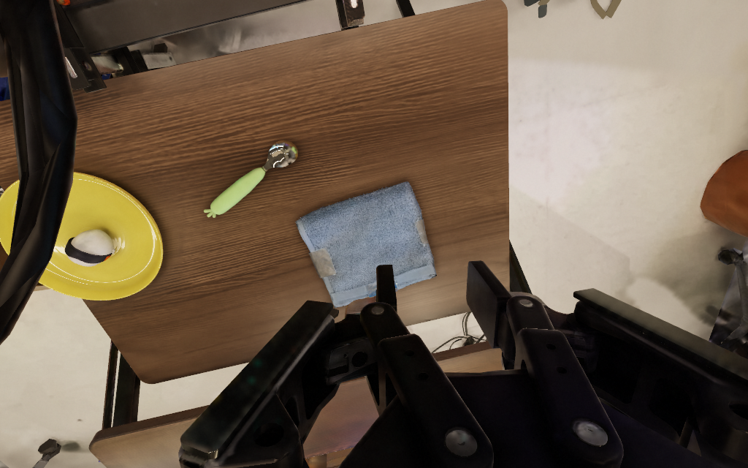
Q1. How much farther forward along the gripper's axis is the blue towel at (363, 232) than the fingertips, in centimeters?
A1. Around 33.4 centimeters to go.

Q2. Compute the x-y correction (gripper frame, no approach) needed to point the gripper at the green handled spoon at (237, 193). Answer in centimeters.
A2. Shift 19.0 centimeters to the left and 2.8 centimeters down.

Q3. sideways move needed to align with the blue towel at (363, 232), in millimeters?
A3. Just about 33 millimeters to the left.

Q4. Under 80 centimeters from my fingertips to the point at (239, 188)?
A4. Yes

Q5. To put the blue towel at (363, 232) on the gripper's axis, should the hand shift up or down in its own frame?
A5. Move the gripper down.

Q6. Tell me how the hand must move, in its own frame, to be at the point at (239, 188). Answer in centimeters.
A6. Using the gripper's own axes, the move from the fingertips to the point at (239, 188) is 18.6 centimeters to the left, 2.1 centimeters down and 29.9 centimeters forward.

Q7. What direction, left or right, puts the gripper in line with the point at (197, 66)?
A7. The point at (197, 66)? left.

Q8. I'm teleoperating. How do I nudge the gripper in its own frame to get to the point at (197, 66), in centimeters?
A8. Measured from the fingertips in the tool frame, the point at (197, 66) lies 21.4 centimeters to the left, 11.7 centimeters up and 29.5 centimeters forward.

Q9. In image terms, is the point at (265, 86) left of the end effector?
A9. Yes

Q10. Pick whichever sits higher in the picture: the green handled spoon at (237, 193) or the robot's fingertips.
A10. The green handled spoon at (237, 193) is higher in the picture.

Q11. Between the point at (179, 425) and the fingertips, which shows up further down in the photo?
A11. In the photo, the point at (179, 425) appears further down.

